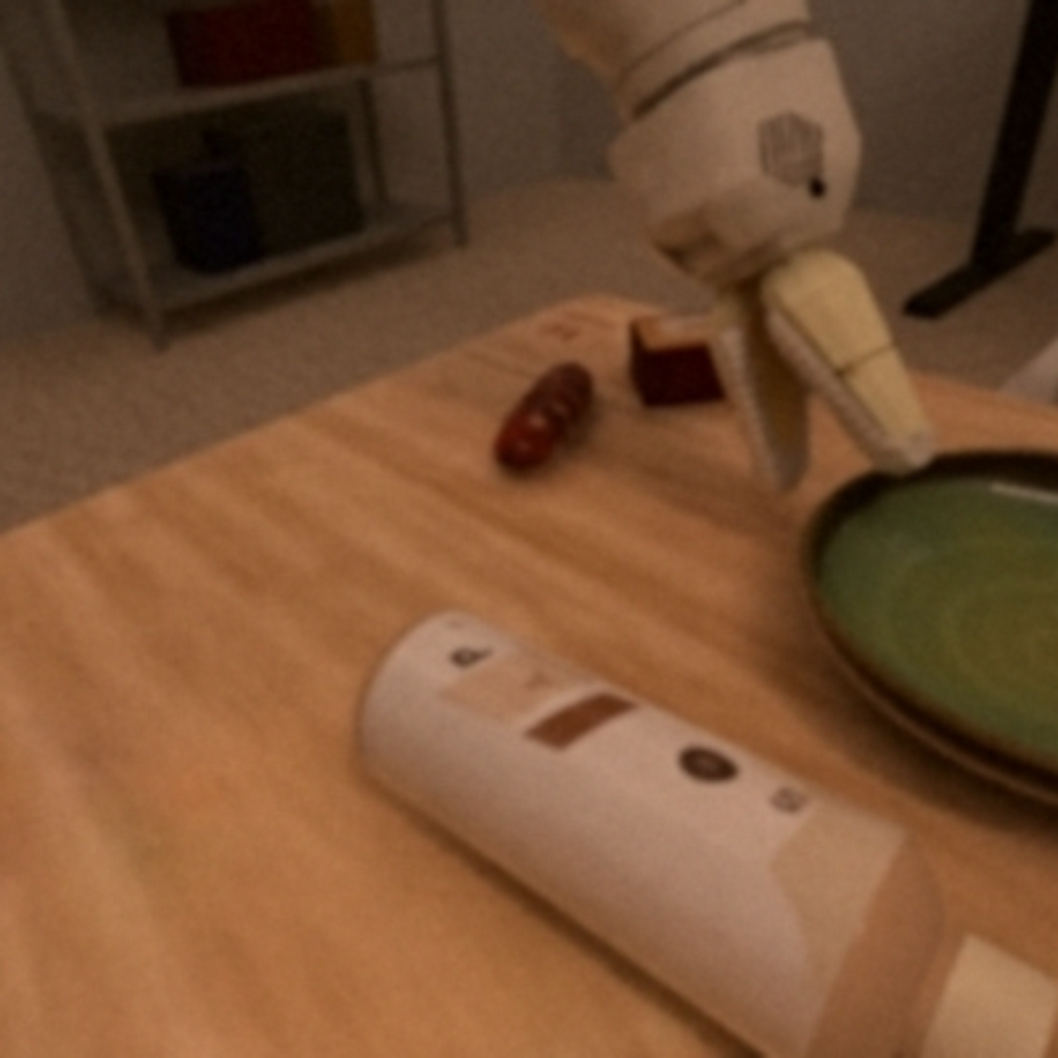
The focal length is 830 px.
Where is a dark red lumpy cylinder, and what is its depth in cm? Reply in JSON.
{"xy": [562, 413], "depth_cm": 50.7}
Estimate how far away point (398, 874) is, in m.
0.28
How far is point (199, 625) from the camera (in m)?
0.41
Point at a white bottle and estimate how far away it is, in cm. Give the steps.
Pixel: (530, 747)
Endpoints: (354, 704), (941, 994)
Size in the image = sqrt((941 - 354)**2 + (994 - 704)**2) = 655 px
Real size ~ 17.8 cm
Depth = focal length * real size / size in the image = 830 * 17.8 / 655 = 22.6 cm
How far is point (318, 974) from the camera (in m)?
0.26
